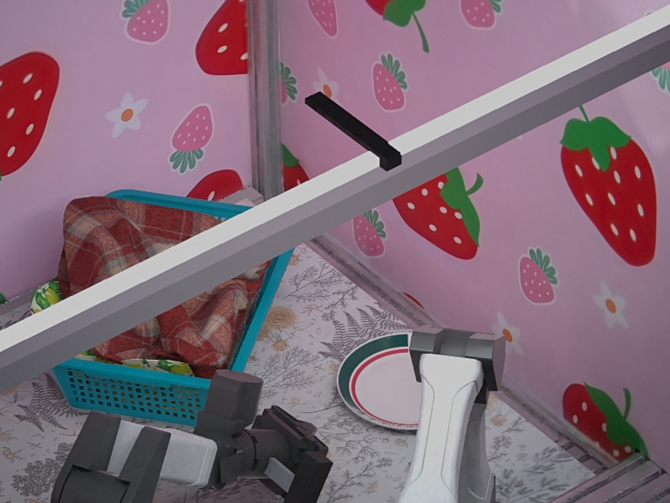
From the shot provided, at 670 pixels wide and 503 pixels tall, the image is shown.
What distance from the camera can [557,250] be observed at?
13.982ft

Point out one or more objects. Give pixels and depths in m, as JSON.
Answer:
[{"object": "blue basket", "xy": [142, 377], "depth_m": 4.267}]

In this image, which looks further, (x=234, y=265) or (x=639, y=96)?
(x=639, y=96)

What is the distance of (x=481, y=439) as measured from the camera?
3.945m

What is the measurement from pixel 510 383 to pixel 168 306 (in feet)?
4.590

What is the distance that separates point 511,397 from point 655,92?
2.094 feet

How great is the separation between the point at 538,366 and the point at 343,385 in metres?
0.245

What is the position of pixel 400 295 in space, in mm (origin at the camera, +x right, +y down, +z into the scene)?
(86, 57, 4621)

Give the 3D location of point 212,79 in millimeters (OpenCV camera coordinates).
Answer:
(-160, -225, 4622)

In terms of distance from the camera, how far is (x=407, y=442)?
4.326 m

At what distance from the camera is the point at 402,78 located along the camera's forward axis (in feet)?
14.403

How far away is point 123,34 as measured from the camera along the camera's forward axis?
4.480m

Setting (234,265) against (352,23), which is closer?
(234,265)

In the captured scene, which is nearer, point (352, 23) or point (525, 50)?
point (525, 50)

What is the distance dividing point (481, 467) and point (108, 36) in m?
0.840

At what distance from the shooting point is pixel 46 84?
443.8cm

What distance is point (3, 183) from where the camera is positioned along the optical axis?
447.7cm

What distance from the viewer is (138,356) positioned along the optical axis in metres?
4.307
